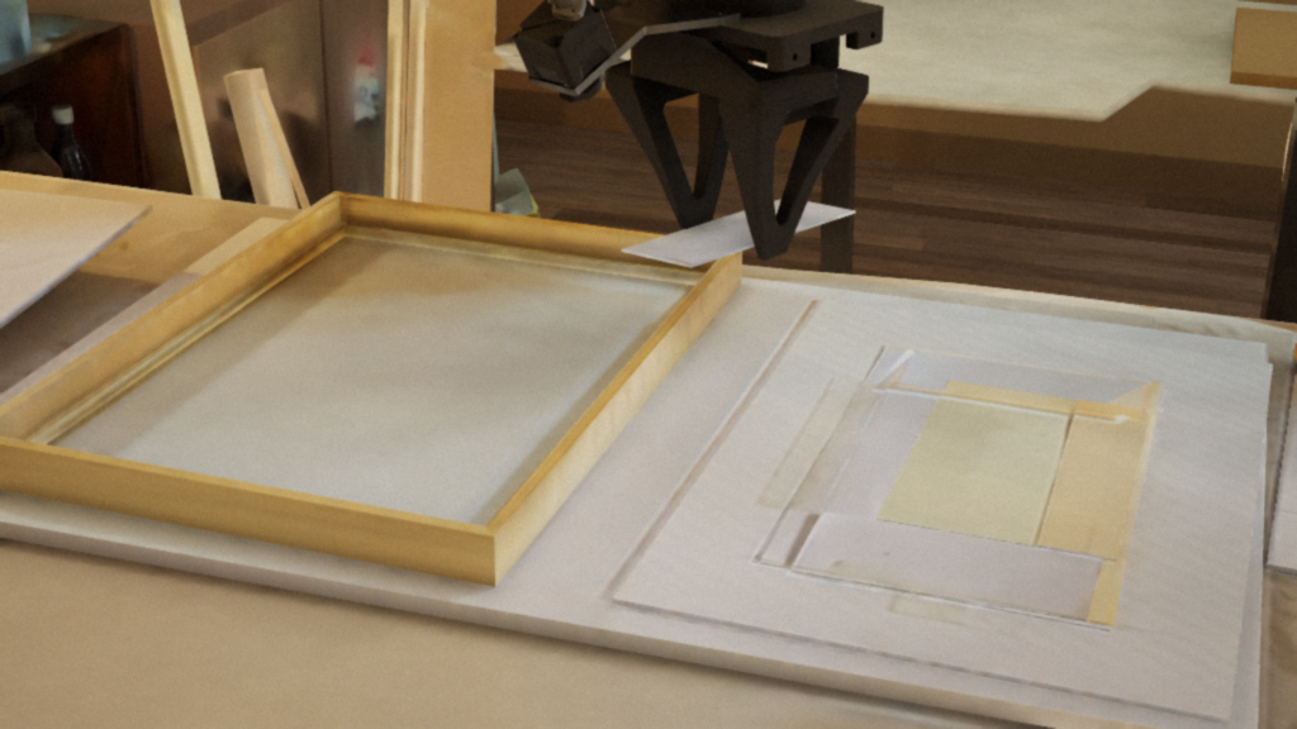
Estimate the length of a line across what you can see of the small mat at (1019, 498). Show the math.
Actual span ≈ 19.2 cm
Endpoints: (723, 441), (1251, 544)
Span in the image = √((1251 - 723)² + (544 - 441)²) = 538 px
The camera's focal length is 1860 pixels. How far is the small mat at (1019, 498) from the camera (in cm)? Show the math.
Distance from the camera = focal length × actual span / span in the image = 1860 × 19.2 / 538 = 66.4 cm
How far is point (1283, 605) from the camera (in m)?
0.62
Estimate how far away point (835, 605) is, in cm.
59.8
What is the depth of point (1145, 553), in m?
0.63
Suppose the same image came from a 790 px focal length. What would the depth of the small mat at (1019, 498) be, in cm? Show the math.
Distance from the camera = focal length × actual span / span in the image = 790 × 19.2 / 538 = 28.2 cm
